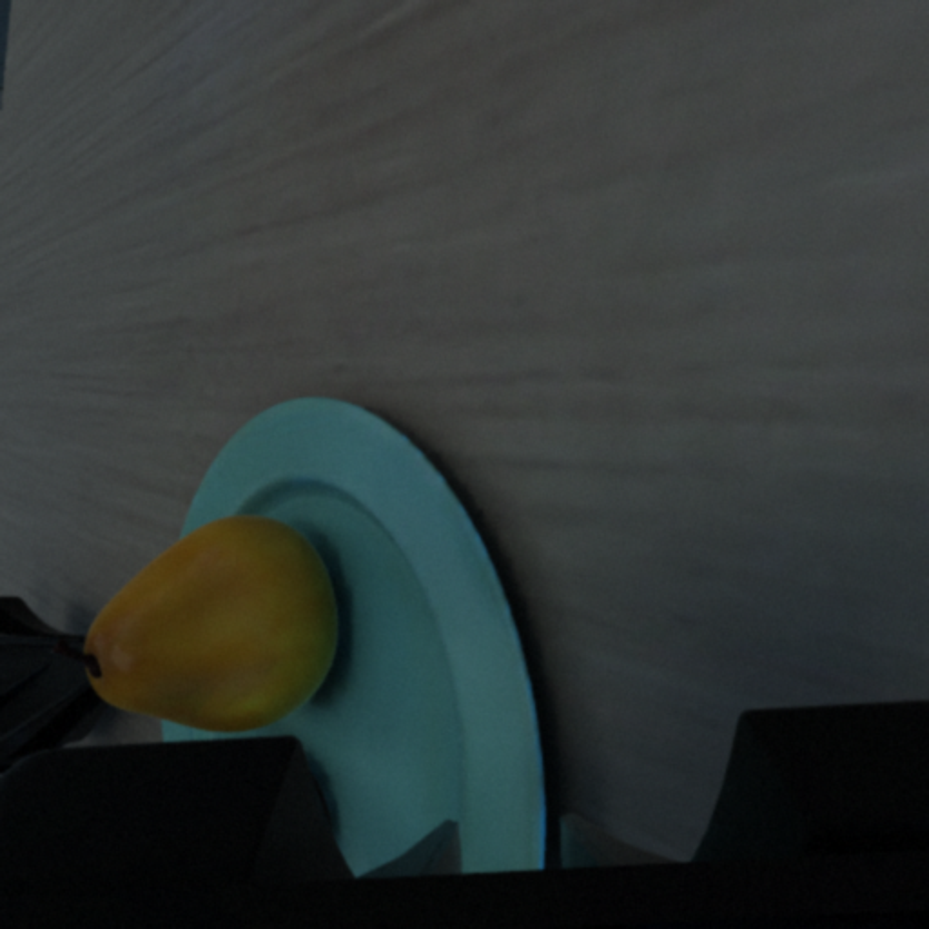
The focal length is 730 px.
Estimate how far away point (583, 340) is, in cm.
20.6
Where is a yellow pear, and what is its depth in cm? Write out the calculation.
Location: (198, 630)
Endpoints: (152, 562), (283, 718)
Size in pixels = √((283 - 152)² + (718 - 562)²) = 204 px
True size ≈ 6.7 cm
Distance = focal length · true size / size in pixels = 730 · 6.7 / 204 = 24.0 cm
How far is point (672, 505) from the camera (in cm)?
18.4
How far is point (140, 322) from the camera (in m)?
0.442
